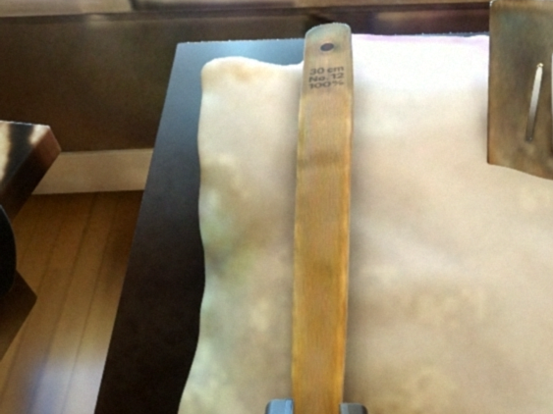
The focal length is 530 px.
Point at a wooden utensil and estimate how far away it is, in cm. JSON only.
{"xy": [317, 122], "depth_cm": 20.8}
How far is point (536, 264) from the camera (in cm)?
18.7
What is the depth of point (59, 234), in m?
1.168
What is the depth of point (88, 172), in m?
1.200
